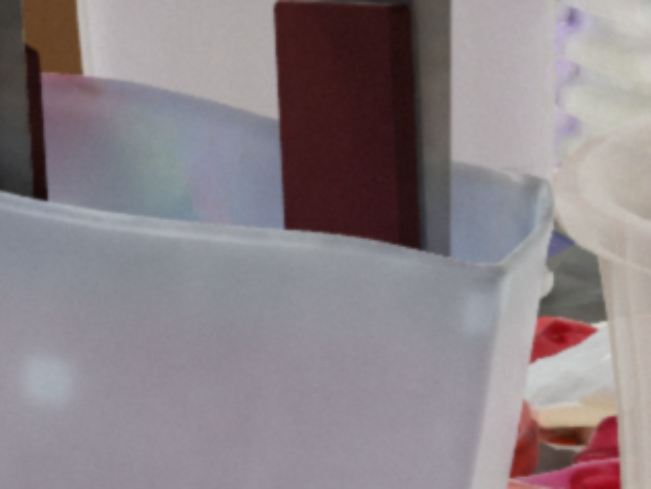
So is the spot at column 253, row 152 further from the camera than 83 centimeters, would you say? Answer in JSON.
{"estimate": false}
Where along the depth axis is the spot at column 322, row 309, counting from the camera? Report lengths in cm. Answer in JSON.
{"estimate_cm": 40.8}
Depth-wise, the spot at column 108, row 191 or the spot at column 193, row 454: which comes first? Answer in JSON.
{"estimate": "spot at column 193, row 454"}
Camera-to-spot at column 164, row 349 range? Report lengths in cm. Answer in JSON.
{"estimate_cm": 41.0}
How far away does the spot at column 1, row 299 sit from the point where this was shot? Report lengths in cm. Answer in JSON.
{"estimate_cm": 41.2}
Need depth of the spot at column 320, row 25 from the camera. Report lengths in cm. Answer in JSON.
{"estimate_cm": 46.9}
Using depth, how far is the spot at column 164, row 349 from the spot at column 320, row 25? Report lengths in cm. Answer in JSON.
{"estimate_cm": 7.1}
